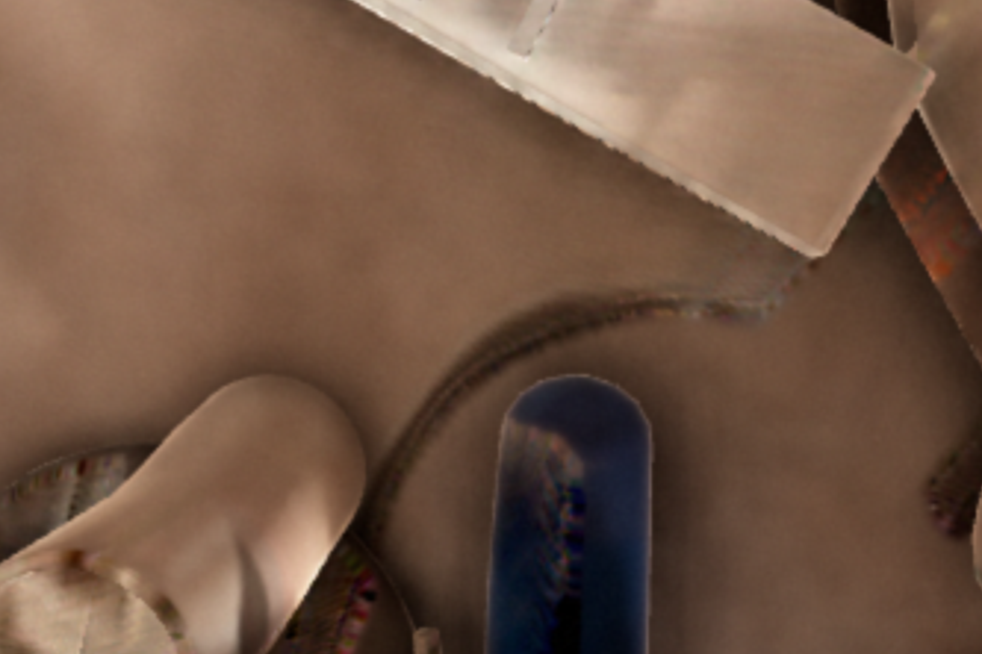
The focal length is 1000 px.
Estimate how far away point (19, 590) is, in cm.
10.6
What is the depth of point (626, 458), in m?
0.13
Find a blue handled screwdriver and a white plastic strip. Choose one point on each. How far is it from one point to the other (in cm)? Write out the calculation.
Blue handled screwdriver: pixel (594, 487), depth ≈ 12.8 cm
White plastic strip: pixel (662, 81), depth ≈ 9.8 cm
Gap in the image plane ≈ 4.5 cm
Depth gap = 12.8 - 9.8 = 3.0 cm
Total distance = sqrt(gap in the image plane^2 + depth gap^2) = sqrt(4.5^2 + 3.0^2) = 5.4 cm
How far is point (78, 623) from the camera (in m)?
0.11
